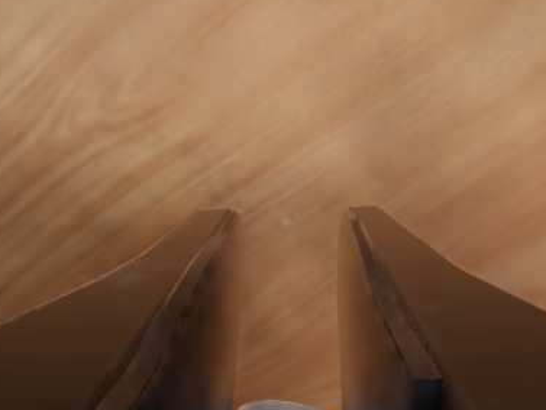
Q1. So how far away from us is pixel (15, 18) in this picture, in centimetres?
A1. 13.0 cm.

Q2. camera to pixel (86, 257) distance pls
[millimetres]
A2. 152 mm.

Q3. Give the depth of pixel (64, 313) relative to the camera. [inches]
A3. 2.4 in.

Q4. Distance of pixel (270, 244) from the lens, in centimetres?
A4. 14.9 cm.

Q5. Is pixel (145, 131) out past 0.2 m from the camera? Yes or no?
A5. No.

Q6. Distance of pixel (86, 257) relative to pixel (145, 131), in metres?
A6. 0.030 m.

